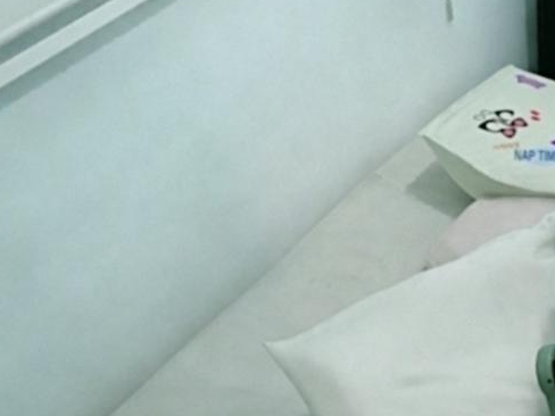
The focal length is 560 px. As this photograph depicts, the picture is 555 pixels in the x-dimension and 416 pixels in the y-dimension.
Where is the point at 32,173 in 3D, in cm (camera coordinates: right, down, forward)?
(-47.2, -5.6, 120.5)

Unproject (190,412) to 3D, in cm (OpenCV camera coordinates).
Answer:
(-21.1, 50.4, 135.0)

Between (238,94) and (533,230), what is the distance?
0.81 meters

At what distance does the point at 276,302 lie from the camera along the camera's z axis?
1.53 metres

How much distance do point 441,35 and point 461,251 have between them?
2.986 feet

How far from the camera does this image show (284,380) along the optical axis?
131.8 centimetres

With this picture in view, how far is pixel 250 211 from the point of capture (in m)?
1.58

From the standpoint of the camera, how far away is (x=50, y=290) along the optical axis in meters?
1.28

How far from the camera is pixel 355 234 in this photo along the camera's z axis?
5.354ft

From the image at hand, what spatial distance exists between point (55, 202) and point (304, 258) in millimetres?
675

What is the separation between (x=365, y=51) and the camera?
170.5 centimetres

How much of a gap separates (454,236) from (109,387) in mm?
950

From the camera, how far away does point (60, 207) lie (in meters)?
1.25

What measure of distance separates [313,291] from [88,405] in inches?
25.02

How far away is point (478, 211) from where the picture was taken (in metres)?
1.36

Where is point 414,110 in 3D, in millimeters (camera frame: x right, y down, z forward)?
(474, -322, 1929)

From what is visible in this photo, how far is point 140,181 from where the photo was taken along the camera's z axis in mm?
1355
